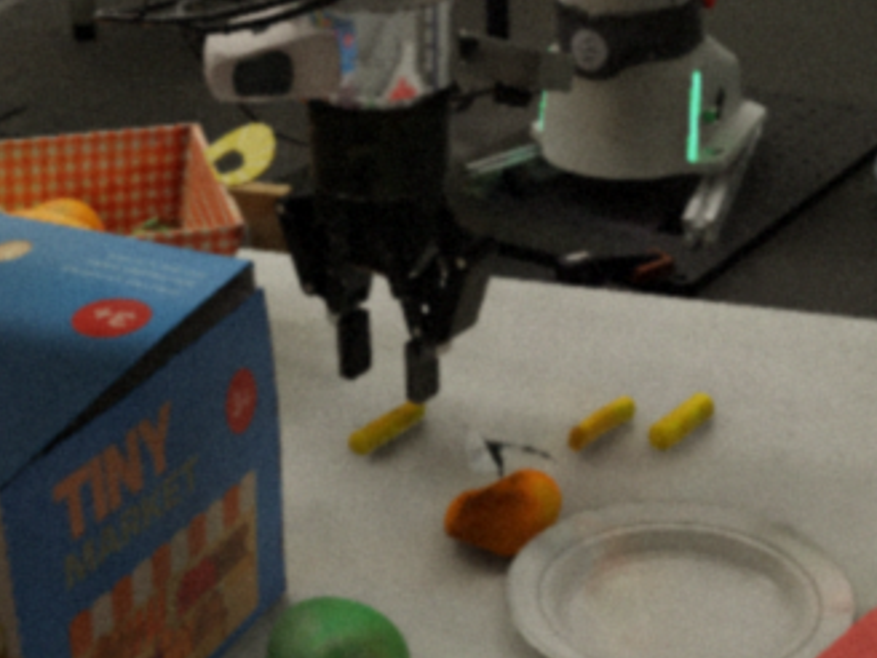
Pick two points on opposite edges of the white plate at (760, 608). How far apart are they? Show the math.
True size ≈ 15.8 cm
Edge pixels: (505, 584), (855, 615)
Size in the image = √((855 − 505)² + (615 − 584)²) = 351 px
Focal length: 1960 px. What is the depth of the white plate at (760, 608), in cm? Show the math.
Distance from the camera = focal length × true size / size in the image = 1960 × 15.8 / 351 = 88.2 cm
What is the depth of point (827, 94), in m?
1.97
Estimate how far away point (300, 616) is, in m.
0.83
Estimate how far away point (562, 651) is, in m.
0.86
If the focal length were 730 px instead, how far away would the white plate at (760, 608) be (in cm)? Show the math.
Distance from the camera = focal length × true size / size in the image = 730 × 15.8 / 351 = 32.9 cm
